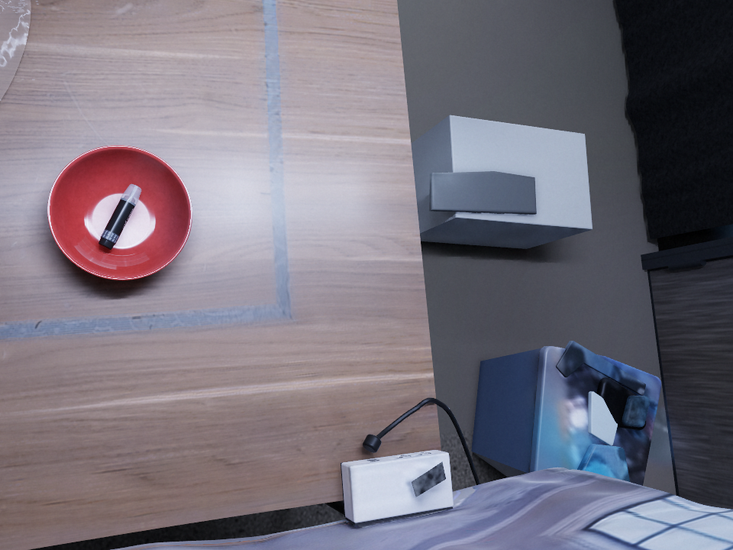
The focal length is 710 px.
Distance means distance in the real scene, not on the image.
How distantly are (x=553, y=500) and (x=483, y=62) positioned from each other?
1546 millimetres

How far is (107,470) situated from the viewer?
845mm

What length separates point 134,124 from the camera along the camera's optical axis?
908mm

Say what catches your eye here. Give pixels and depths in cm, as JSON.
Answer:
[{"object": "white power outlet box", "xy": [416, 489], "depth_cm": 93.2}, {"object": "black marker", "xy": [108, 241], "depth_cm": 85.4}, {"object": "bin", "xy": [530, 403], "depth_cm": 168.6}]

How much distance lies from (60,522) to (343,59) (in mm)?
707

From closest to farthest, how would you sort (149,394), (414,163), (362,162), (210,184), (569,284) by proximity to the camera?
1. (149,394)
2. (210,184)
3. (362,162)
4. (414,163)
5. (569,284)

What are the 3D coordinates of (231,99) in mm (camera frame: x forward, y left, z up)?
(956, 182, 236)

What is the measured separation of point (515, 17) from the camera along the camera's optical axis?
218.7 centimetres

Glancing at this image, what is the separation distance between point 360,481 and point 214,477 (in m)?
0.184

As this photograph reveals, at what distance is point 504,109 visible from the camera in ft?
6.985

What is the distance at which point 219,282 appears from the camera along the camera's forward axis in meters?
0.919

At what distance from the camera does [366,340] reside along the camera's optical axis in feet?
3.210

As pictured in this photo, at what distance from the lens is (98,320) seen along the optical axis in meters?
0.863

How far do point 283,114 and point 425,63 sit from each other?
3.878ft

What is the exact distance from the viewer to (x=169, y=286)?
89.7 cm

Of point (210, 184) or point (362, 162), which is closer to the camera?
point (210, 184)

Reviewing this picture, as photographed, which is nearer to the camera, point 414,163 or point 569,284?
point 414,163

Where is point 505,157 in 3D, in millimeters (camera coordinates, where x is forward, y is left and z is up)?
(1740, -339, 287)
